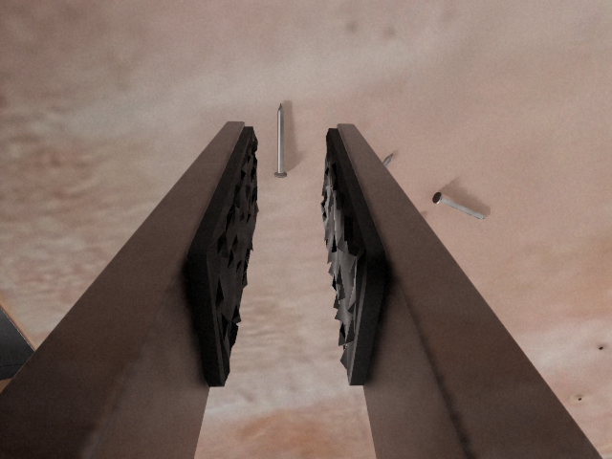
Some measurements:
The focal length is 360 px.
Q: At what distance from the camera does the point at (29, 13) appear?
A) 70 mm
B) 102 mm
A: B)
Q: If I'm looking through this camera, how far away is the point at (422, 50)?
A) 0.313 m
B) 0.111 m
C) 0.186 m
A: B)
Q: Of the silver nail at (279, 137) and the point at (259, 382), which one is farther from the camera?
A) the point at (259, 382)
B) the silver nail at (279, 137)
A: A)
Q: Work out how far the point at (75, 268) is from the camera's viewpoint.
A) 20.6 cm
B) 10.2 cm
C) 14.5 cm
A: C)
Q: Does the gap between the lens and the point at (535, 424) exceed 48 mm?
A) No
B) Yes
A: A)
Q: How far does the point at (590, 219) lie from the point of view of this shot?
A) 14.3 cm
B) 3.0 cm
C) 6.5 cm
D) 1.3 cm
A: A)
